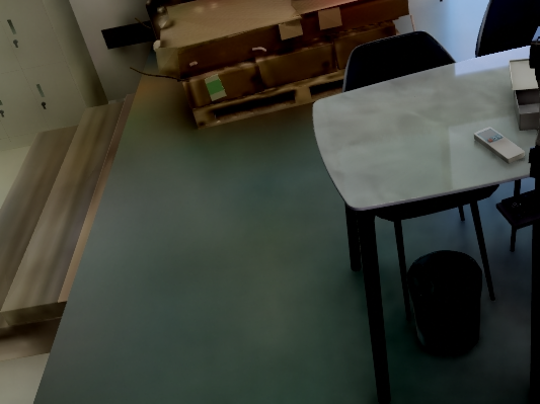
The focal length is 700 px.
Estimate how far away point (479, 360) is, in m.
2.292
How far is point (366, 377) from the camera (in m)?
2.314
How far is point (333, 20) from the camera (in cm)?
361.9
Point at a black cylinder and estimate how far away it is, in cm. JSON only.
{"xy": [447, 286], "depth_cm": 241.7}
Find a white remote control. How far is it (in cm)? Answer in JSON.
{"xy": [500, 150], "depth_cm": 189.7}
